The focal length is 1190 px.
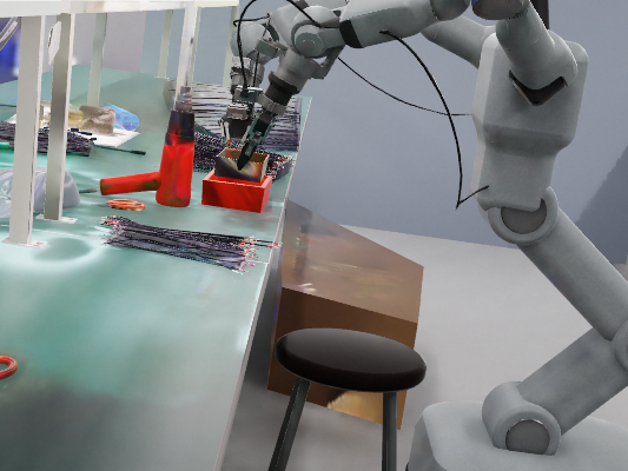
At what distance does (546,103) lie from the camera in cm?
245.2

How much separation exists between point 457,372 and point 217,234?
7.028 ft

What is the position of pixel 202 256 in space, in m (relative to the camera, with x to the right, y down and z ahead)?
(-0.188, 0.035, 1.997)

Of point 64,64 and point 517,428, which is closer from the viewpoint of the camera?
point 64,64

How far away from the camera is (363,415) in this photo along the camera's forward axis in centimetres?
352.5

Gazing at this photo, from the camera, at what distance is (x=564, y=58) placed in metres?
2.294

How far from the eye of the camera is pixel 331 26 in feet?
7.136

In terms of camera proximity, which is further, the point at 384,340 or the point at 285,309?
the point at 285,309

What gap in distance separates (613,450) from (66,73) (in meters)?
1.530

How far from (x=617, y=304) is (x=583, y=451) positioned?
366 mm

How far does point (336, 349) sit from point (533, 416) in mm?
470

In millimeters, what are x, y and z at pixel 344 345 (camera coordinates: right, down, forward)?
(68, 244, 2625)

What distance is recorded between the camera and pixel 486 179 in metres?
2.544

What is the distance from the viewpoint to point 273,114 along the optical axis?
2.257 meters

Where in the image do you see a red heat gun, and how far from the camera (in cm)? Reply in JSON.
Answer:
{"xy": [174, 181], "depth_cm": 242.1}

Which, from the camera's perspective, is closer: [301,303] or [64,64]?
[64,64]

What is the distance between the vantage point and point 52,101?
6.880ft

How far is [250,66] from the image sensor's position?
8.424 ft

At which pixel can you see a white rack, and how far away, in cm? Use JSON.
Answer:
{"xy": [18, 206], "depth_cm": 191.7}
